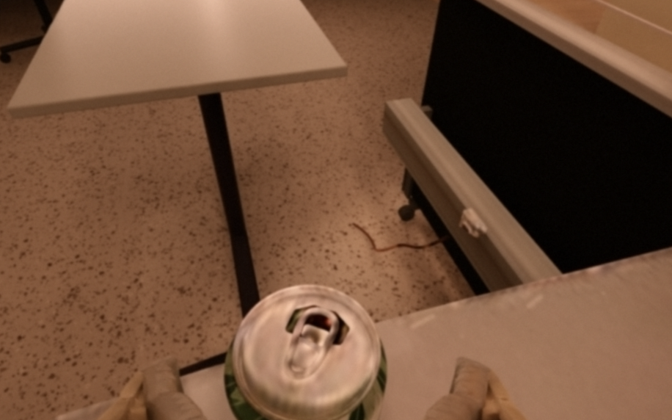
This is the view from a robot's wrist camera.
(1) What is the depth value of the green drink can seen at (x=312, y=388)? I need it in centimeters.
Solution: Looks like 14.1 cm.
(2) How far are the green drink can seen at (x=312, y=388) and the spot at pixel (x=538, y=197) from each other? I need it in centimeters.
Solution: I'd say 87.1 cm.
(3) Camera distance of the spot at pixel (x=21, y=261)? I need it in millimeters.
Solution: Its depth is about 1397 mm.
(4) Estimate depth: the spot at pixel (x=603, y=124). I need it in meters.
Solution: 0.704 m or so.
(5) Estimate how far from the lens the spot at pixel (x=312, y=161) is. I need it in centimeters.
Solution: About 183.1 cm.
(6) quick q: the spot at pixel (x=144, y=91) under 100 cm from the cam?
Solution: Yep
